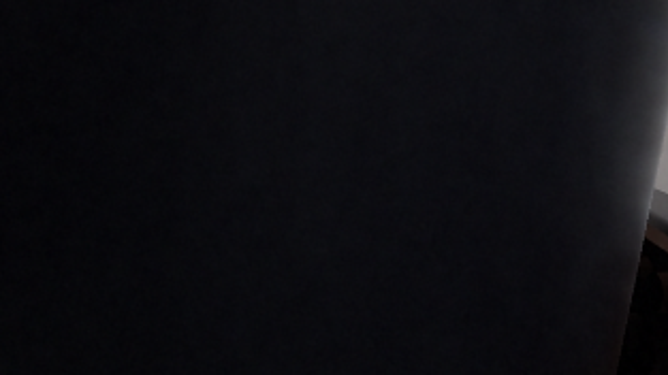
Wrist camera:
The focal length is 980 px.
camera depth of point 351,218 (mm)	45
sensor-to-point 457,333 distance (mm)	51
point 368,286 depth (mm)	47
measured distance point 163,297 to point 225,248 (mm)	4
